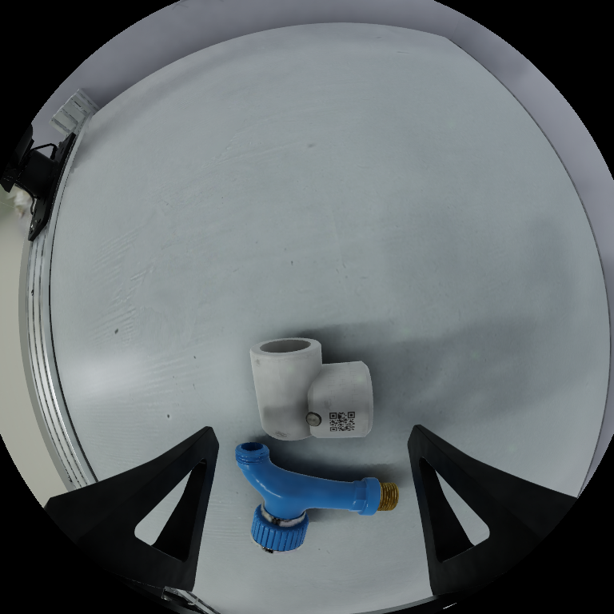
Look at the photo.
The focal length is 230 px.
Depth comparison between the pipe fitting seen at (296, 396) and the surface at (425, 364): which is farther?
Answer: surface at (425, 364)
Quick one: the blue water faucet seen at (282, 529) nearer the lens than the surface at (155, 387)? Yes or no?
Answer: yes
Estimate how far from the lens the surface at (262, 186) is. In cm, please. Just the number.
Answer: 14.0
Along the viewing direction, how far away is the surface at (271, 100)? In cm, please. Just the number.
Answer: 14.7
